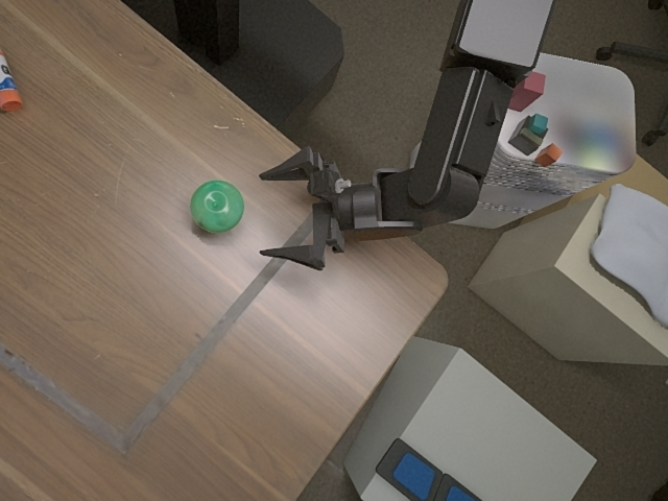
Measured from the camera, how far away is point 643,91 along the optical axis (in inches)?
78.33

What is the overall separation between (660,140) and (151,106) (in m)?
1.961

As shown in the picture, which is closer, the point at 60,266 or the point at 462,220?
the point at 60,266

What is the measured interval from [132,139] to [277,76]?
2.681 feet

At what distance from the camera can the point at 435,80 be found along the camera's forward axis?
71.78 inches

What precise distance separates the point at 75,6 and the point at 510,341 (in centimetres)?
151.1

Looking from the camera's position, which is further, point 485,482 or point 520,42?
point 485,482

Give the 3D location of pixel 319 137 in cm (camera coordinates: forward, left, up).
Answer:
(170.2, 4.7, 37.6)

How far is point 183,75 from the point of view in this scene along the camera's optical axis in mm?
749

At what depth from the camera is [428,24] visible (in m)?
1.858

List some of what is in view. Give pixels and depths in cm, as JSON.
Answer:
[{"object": "beige box", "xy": [603, 301], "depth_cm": 125.0}]

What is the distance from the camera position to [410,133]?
1768mm

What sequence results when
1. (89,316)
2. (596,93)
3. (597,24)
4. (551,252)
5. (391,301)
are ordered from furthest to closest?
(597,24)
(551,252)
(596,93)
(391,301)
(89,316)

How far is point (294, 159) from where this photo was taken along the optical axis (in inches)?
24.76

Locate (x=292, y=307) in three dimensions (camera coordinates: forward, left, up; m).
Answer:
(0.720, 0.058, -0.080)

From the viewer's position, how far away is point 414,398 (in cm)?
140.1

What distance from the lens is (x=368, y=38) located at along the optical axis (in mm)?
1802

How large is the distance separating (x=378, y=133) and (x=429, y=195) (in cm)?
124.6
